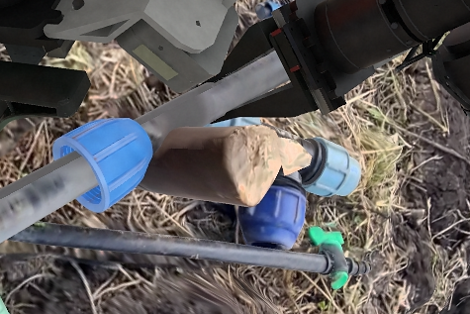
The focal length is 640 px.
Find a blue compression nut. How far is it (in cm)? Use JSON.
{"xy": [119, 155], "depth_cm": 39.5}
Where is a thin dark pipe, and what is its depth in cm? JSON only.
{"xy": [125, 242], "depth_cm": 51.7}
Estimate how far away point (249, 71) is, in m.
0.510
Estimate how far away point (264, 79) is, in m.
0.518
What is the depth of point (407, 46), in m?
0.427
